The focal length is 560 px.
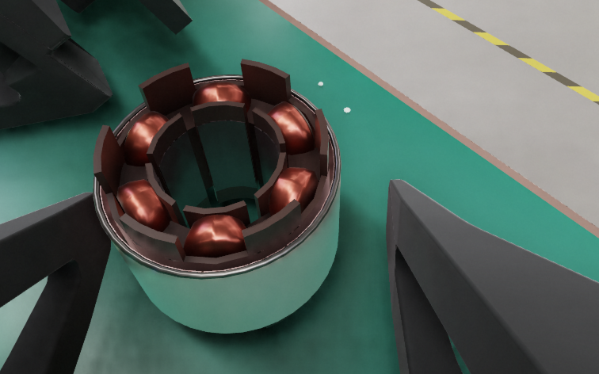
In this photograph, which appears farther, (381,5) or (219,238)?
(381,5)

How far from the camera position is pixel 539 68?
3.798 feet

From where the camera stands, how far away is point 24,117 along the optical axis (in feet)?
0.48

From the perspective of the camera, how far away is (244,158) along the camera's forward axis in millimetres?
122

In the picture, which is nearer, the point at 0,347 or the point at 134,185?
the point at 134,185

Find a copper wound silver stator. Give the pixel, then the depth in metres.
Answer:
(230, 113), 0.110 metres

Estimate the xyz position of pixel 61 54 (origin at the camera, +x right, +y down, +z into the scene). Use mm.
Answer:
(-58, -33, 138)

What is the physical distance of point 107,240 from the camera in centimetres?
12.1

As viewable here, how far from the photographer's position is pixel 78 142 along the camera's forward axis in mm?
153

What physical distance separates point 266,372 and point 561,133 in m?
1.08

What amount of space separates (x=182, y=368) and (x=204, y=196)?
0.04 metres

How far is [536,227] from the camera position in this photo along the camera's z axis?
134 millimetres

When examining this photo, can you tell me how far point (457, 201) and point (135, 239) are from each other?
3.13 inches

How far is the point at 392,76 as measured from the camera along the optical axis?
1.16m

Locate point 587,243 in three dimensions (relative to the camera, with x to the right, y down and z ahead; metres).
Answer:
(0.068, 0.013, 0.131)

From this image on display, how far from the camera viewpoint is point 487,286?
5.7 centimetres

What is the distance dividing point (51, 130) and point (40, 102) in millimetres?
15
